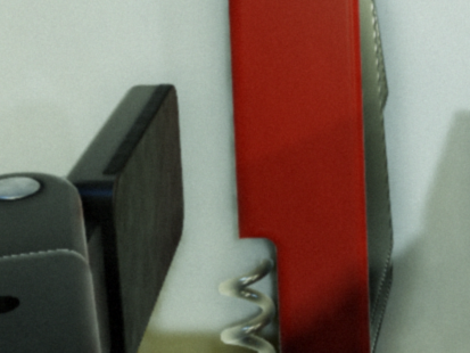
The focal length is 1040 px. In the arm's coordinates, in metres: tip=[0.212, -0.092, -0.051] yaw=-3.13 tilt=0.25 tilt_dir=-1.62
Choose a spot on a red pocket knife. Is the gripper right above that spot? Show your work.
Red pocket knife: at (327, 150)
Going straight down, the gripper lands at: (341, 148)
Gap right in the picture ≈ -0.002 m
Gap up in the picture ≈ 0.000 m
Picture right, in the arm's axes = (cos(yaw), sin(yaw)) = (cos(-3.13), sin(-3.13)) = (-1.000, -0.012)
Picture up, in the arm's axes = (-sin(yaw), cos(yaw)) = (0.012, -1.000)
Move = gap right * picture right + gap up * picture up = -0.002 * (-1.000, -0.012) + 0.000 * (0.012, -1.000) = (0.002, 0.000) m
Goal = tip + move = (0.212, -0.092) + (0.002, 0.000) = (0.214, -0.092) m
Distance to move = sqrt(0.002^2 + 0.000^2) = 0.002 m
Lined up (within 0.02 m)? 0.002 < 0.02, so yes
